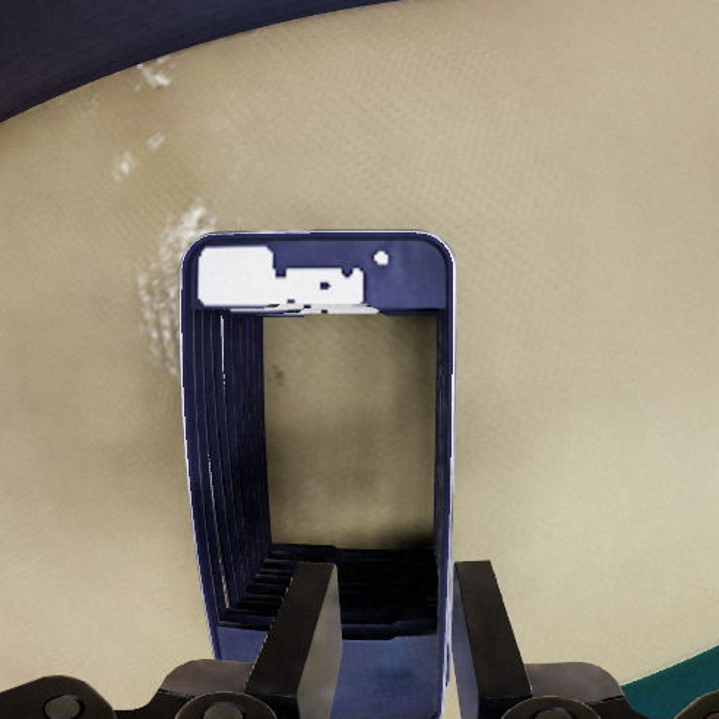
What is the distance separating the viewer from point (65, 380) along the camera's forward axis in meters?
0.218

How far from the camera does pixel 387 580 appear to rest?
189mm

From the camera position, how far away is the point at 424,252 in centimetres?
13.3

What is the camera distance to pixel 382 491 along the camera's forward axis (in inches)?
8.44

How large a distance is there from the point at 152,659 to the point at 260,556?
0.379ft

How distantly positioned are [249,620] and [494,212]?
0.180 meters

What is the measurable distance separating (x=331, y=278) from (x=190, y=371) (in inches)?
1.86

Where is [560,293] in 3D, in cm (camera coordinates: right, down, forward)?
(8.4, -2.7, 20.2)

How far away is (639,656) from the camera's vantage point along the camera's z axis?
0.218 metres

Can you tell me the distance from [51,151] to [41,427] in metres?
0.134

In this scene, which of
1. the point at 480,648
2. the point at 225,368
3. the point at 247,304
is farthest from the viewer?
the point at 225,368

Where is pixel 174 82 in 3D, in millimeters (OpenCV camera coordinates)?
(-87, -124, 202)

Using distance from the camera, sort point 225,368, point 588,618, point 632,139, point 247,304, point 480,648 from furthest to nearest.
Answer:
point 588,618 > point 632,139 > point 225,368 > point 247,304 > point 480,648

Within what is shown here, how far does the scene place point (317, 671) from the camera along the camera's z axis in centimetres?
6.7

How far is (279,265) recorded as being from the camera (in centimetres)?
13.6

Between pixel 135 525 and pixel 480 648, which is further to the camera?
pixel 135 525

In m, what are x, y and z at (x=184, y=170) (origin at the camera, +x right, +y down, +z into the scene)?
(-0.078, -0.081, 0.206)

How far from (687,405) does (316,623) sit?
207 millimetres

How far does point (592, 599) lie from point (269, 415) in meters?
0.177

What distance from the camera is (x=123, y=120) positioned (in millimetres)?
205

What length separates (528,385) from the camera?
0.207m

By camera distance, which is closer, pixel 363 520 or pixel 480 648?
pixel 480 648

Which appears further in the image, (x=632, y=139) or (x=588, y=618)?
(x=588, y=618)
